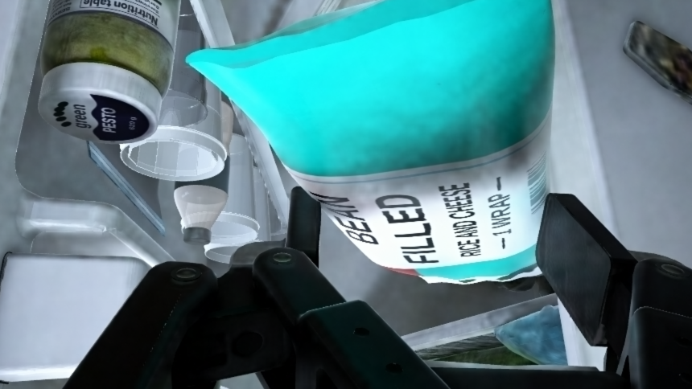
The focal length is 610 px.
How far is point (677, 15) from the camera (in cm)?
36.8
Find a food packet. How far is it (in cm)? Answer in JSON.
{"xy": [389, 140], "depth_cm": 10.2}
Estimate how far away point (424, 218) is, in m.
0.154
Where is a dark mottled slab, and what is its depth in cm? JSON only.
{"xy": [669, 65], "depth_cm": 33.7}
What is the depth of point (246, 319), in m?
0.113
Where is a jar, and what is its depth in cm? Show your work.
Position in the image: (106, 31)
Opposite edges: (50, 12), (176, 35)
Apparent size = √((176 - 50)² + (35 - 12)²) = 128 px
True size ≈ 8.0 cm
Distance from the camera = focal length · true size / apparent size = 610 · 8.0 / 128 = 38.1 cm
